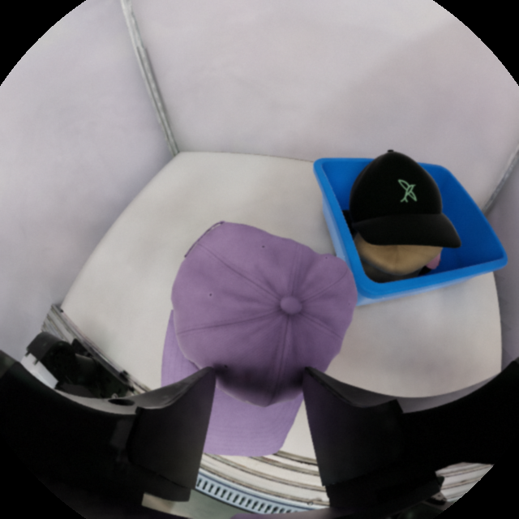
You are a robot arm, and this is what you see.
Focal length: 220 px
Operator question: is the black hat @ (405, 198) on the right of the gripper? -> Yes.
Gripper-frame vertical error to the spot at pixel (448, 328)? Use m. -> 0.155m down.
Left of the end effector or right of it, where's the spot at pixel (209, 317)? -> Left.
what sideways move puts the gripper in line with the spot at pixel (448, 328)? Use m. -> 0.384m right.
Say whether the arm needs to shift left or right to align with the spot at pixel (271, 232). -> Right.
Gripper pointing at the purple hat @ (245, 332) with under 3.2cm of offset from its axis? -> Yes.
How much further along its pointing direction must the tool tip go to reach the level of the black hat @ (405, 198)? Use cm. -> 21.9cm.
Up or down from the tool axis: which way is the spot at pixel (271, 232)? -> Down.
